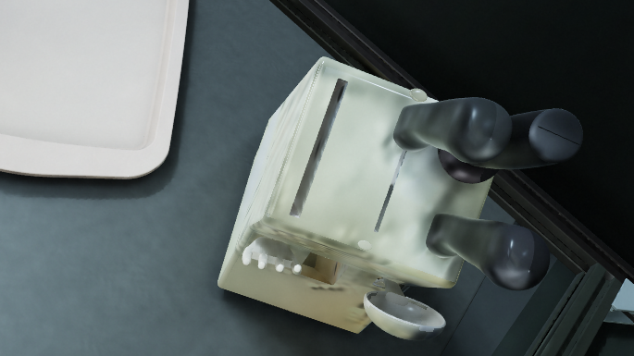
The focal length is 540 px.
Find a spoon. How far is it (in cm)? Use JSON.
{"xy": [415, 319], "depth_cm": 21.0}
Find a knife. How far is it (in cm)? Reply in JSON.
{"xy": [518, 254], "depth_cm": 13.9}
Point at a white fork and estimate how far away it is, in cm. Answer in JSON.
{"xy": [286, 259], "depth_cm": 20.9}
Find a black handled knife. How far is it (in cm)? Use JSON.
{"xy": [472, 141], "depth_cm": 13.8}
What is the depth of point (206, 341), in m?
0.263
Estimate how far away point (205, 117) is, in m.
0.341
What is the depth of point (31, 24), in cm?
33.8
